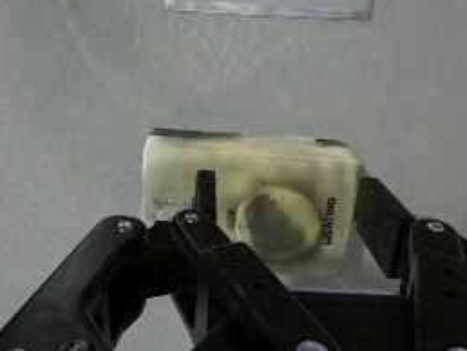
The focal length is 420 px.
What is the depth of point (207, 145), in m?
0.222
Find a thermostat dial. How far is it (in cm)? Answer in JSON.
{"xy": [292, 219], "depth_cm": 21.3}
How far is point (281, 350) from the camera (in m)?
0.070
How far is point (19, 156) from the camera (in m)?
0.255
